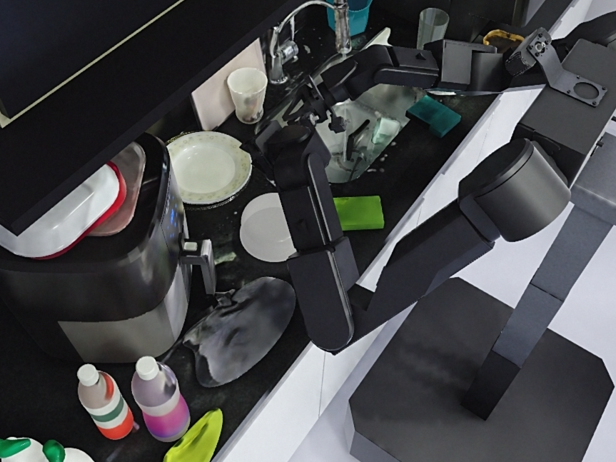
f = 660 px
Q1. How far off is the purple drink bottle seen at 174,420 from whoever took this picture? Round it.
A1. approximately 110 centimetres

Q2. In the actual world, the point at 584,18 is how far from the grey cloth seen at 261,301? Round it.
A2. approximately 201 centimetres

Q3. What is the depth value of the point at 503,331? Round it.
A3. approximately 147 centimetres

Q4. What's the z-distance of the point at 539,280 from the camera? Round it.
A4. approximately 128 centimetres

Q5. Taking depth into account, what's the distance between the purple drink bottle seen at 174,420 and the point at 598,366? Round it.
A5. approximately 135 centimetres

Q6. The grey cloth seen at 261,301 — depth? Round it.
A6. approximately 129 centimetres

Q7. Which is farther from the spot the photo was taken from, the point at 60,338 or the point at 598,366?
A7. the point at 598,366

